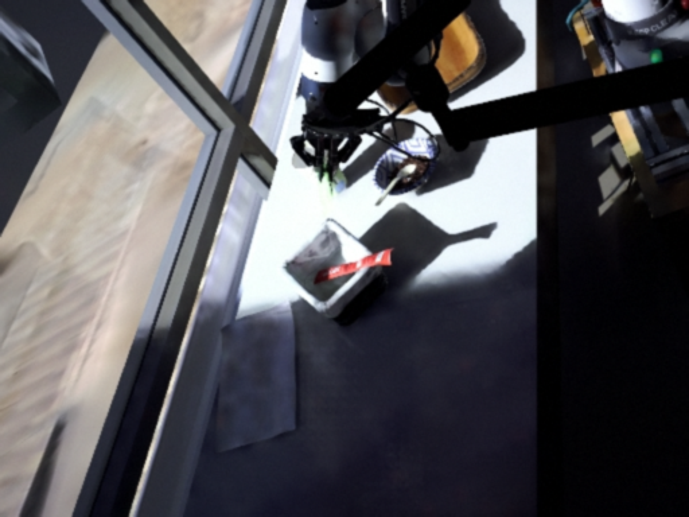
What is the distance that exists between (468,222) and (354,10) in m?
0.450

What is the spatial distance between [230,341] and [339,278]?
0.885ft

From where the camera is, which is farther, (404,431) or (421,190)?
(421,190)

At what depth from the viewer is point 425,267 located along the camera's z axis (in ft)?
4.625

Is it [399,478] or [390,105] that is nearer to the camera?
[399,478]

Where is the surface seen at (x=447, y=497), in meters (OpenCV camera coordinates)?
(0.153, 0.356, 1.125)

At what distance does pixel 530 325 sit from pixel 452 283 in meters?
0.182

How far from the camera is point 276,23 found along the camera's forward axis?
2.223 metres

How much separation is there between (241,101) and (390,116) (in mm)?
921

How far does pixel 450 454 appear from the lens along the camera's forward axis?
116.3 cm

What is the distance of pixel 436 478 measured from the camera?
1151mm

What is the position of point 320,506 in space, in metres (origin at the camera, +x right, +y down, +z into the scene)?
(-0.038, 0.403, 1.225)

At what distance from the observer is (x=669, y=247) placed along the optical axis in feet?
6.644

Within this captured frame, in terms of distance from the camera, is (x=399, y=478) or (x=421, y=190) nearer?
(x=399, y=478)

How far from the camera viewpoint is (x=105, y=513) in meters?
1.379

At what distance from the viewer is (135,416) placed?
1.491m

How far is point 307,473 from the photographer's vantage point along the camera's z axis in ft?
4.189
